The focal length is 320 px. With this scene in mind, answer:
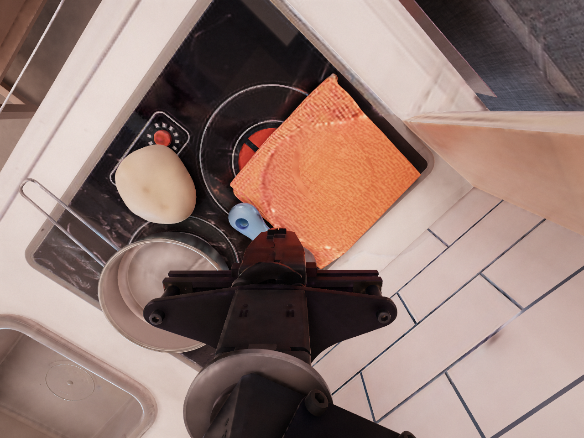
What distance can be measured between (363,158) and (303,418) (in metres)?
0.192

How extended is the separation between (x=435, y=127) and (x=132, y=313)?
0.267 metres

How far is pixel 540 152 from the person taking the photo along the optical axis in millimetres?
117

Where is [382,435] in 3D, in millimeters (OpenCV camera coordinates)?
(20, 48, 71)

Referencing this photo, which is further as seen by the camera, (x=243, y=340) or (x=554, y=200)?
(x=554, y=200)

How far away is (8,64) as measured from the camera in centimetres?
63.3

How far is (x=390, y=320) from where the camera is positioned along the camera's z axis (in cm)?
12.7

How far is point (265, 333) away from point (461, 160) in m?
0.175

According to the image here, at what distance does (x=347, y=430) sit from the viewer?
0.219ft

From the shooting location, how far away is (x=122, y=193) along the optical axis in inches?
8.16

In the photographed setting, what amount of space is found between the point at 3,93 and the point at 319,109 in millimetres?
955

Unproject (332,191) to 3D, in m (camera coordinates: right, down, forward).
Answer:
(0.030, -0.021, 0.237)

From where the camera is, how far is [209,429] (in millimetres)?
81

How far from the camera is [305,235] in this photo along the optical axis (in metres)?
0.245

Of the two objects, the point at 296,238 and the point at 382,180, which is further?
the point at 382,180

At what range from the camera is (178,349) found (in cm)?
25.5
